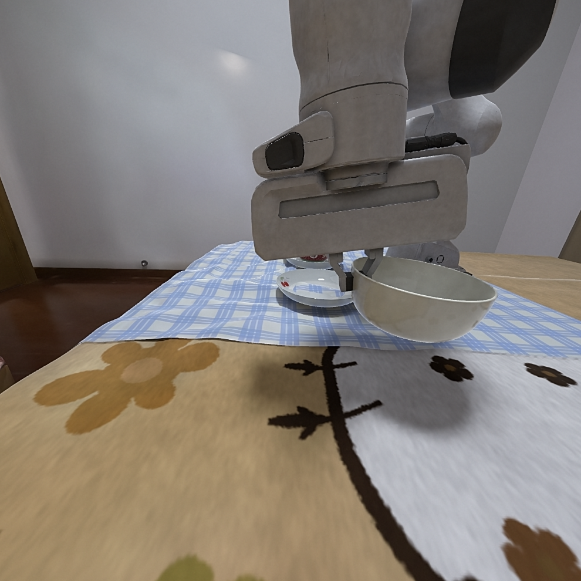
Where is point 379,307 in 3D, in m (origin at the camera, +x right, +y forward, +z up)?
(0.083, 0.221, -0.015)

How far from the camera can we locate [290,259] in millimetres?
690

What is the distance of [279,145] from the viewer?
18.7 cm

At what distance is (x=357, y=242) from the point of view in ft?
0.745

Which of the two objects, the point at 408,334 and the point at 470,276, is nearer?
the point at 408,334

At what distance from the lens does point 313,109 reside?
0.593 ft

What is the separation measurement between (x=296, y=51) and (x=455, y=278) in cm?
27.3

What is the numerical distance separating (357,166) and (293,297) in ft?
0.939

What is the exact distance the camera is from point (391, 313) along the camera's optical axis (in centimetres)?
21.5

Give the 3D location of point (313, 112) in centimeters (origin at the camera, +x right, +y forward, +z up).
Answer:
(1.7, 18.2, 13.6)

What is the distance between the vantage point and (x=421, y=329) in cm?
20.9

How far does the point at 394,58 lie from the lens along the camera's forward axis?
0.539 feet

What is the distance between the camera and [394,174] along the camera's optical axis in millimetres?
204

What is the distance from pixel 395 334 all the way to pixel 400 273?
0.120m

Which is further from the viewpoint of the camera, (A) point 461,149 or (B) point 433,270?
(B) point 433,270

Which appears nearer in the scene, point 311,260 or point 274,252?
point 274,252

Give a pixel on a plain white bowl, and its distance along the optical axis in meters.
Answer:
(448, 293), 0.287 meters

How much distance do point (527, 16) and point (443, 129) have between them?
1.455ft
